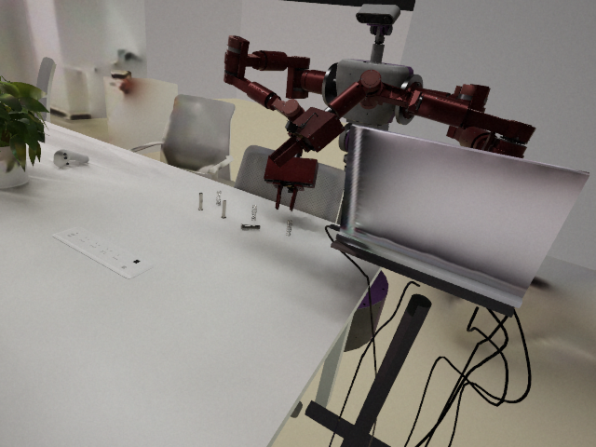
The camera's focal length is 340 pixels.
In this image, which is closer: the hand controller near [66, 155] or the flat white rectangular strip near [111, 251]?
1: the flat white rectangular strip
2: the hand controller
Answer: 1: the flat white rectangular strip
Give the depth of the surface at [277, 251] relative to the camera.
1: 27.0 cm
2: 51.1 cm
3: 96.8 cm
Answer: 3: 96.8 cm
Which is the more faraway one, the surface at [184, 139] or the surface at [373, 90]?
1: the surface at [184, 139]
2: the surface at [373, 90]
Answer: 1: the surface at [184, 139]
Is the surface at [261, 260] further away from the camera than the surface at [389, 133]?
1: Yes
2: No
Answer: 1: Yes
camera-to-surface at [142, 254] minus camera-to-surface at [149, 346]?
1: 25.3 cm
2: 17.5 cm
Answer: 1: 25.3 cm
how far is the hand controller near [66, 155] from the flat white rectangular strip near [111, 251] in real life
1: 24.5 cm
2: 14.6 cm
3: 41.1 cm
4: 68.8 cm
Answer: 4: 68.8 cm
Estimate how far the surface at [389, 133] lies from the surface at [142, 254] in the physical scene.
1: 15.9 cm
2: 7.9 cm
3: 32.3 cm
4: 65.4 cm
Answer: 4: 65.4 cm
